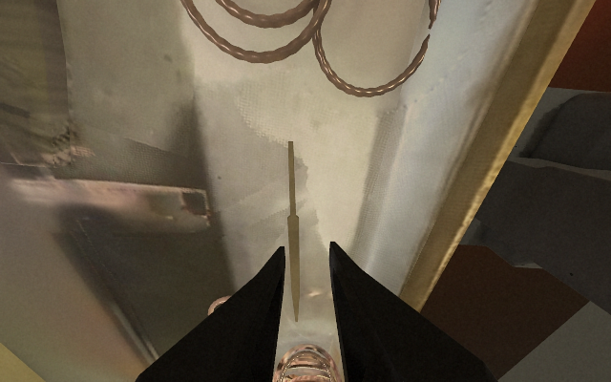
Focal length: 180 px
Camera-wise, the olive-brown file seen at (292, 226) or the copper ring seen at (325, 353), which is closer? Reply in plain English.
Looks like the olive-brown file.
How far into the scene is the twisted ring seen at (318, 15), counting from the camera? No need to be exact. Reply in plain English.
Its depth is about 7 centimetres.
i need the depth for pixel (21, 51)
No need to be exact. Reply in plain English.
Close to 8 centimetres.
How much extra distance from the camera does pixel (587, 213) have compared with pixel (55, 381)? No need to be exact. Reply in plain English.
by 6 centimetres
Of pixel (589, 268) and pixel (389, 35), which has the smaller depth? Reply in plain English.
Pixel (389, 35).
